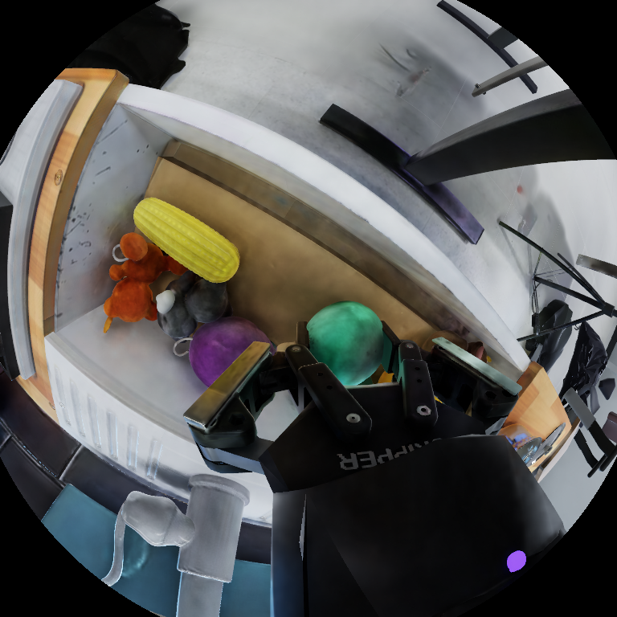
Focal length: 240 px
Distance of the yellow corn toy at x=159, y=227 from the lens, in cm?
Roughly 12.7 centimeters from the viewpoint.
Report the depth difference of the point at x=198, y=386 with respect to the orange plush at x=132, y=288. (Unit: cm)
2.3 centimeters more distance.
The point at x=291, y=314 and the point at x=465, y=433: which of them is farther from the lens?
My answer is the point at x=291, y=314.
In terms of distance to the camera, which is greater: the point at x=104, y=321 or the point at x=90, y=359?
That's the point at x=104, y=321.
How do the point at x=456, y=431 and the grey plush toy at x=214, y=304 compare, which is closer to the camera?
The point at x=456, y=431 is in front.
